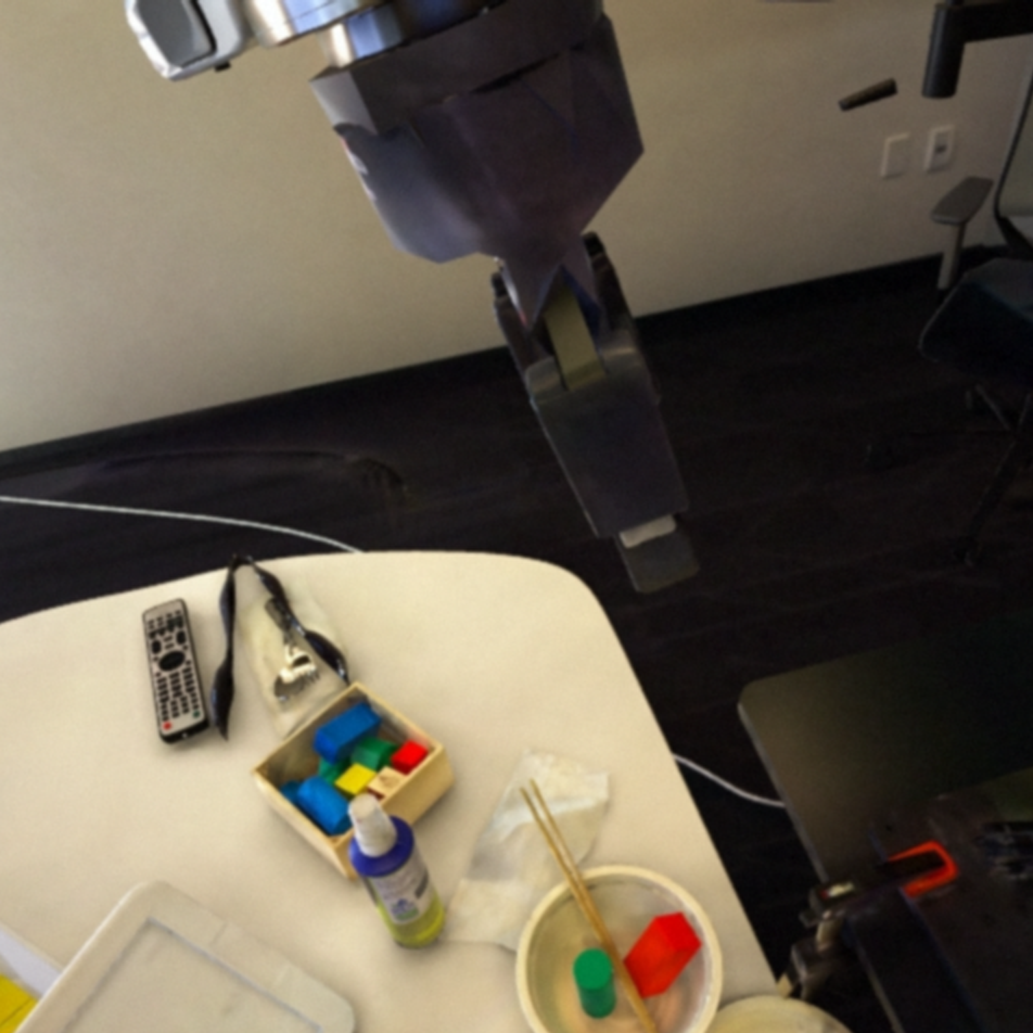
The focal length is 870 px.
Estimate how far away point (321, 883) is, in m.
0.785
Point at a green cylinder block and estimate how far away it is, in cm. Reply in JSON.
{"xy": [599, 980], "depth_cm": 64.3}
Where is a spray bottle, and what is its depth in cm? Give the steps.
Pixel: (410, 904)
Endpoints: (371, 898), (428, 871)
Apparent size = √((428 - 371)² + (898 - 871)²) = 63 px
Real size ≈ 4.7 cm
Distance = focal length × real size / apparent size = 870 × 4.7 / 63 = 64.9 cm
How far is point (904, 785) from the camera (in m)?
0.649
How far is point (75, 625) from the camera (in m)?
1.061
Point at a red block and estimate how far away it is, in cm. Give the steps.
Pixel: (653, 954)
Endpoints: (634, 986), (687, 920)
Apparent size = √((687 - 634)² + (986 - 920)²) = 85 px
Real size ≈ 6.5 cm
Distance = focal length × real size / apparent size = 870 × 6.5 / 85 = 66.5 cm
